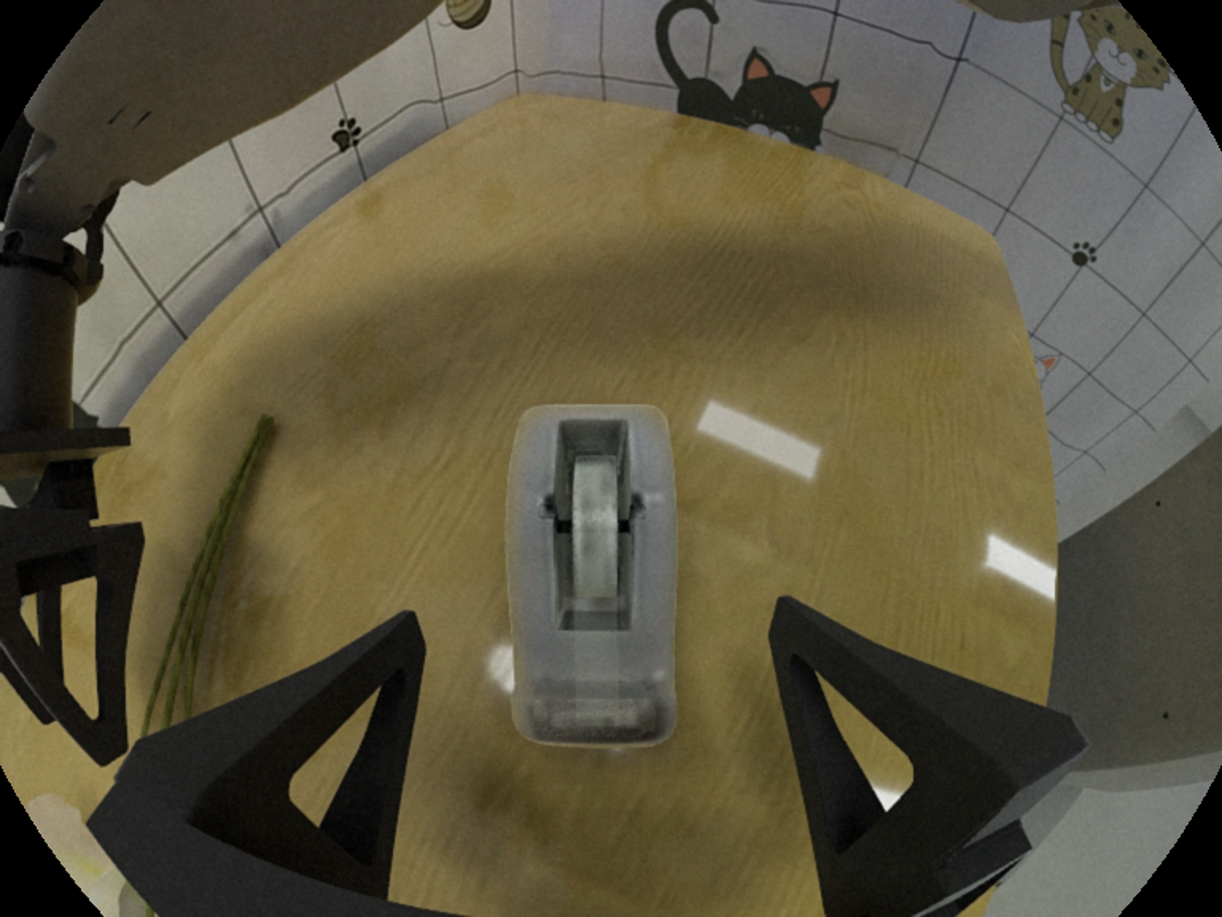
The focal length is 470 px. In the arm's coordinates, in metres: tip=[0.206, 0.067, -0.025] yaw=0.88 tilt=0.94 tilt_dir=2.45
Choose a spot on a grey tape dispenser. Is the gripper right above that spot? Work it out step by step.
Grey tape dispenser: at (607, 516)
Going straight down, the gripper lands at: (595, 636)
Offset right in the image ~ 0.004 m
Offset up in the image ~ 0.030 m
Image right, in the arm's axes = (cos(yaw), sin(yaw)) = (cos(0.88), sin(0.88)) = (0.637, 0.771)
Image up, in the arm's axes = (-sin(yaw), cos(yaw)) = (-0.771, 0.637)
Move = offset right * image right + offset up * image up = 0.004 * (0.637, 0.771) + 0.030 * (-0.771, 0.637) = (-0.021, 0.022) m
Target = tip + move = (0.206, 0.067) + (-0.021, 0.022) = (0.185, 0.089) m
Length of the move = sqrt((-0.021)**2 + 0.022**2) = 0.030 m
Lined up (within 0.02 m)? 0.030 >= 0.02, so no
